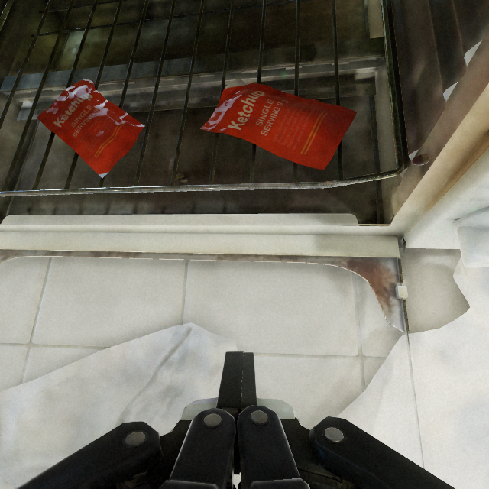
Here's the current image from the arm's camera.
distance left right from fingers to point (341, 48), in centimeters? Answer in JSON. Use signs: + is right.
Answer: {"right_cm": 5.9}
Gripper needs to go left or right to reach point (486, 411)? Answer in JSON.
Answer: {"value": "right"}
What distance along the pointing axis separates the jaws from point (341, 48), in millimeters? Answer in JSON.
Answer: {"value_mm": 77}
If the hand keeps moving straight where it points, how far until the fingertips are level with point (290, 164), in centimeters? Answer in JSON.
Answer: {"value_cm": 8.7}
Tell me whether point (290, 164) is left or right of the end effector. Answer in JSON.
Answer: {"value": "right"}
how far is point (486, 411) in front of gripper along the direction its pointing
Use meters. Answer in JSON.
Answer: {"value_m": 0.022}
